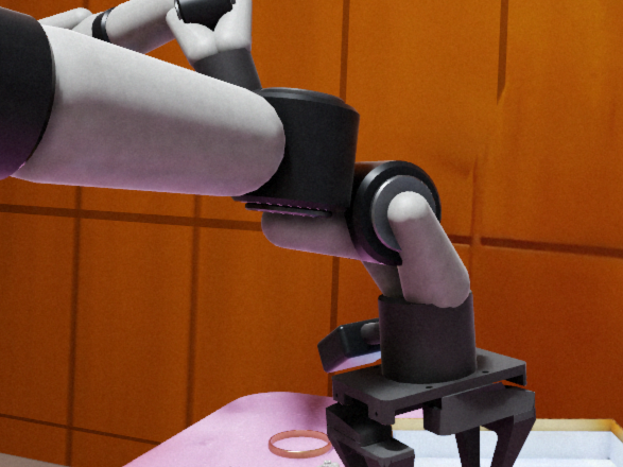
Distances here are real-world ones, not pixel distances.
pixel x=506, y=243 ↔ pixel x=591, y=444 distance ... 1.0 meters
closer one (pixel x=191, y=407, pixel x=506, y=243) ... pixel x=506, y=243
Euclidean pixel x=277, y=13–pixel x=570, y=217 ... 0.9 meters
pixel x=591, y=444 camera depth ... 0.8 meters
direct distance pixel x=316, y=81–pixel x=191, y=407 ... 0.9 meters
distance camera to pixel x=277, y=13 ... 2.0 meters
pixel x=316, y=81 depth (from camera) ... 1.9 meters
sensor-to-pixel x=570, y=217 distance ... 1.7 meters
